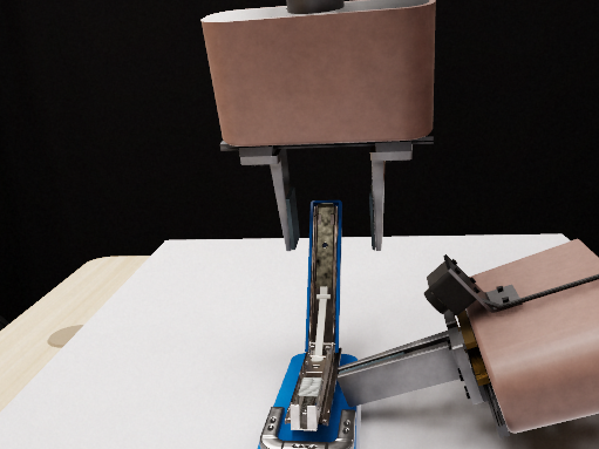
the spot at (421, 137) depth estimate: 41 cm.
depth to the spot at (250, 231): 165 cm.
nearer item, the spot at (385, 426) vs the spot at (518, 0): The spot at (385, 426).
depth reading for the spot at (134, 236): 166 cm.
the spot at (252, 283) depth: 65 cm.
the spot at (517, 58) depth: 149 cm.
